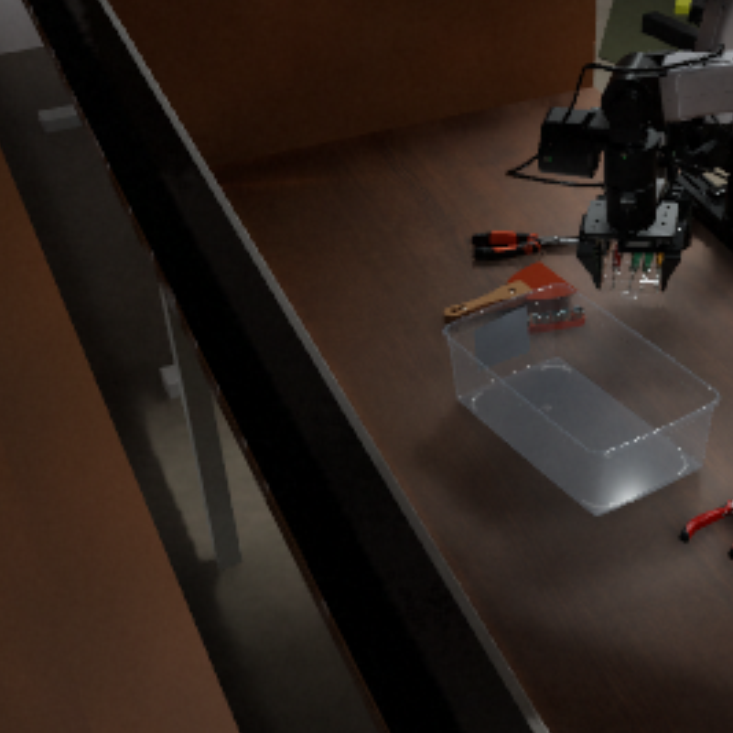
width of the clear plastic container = 0.20 m.
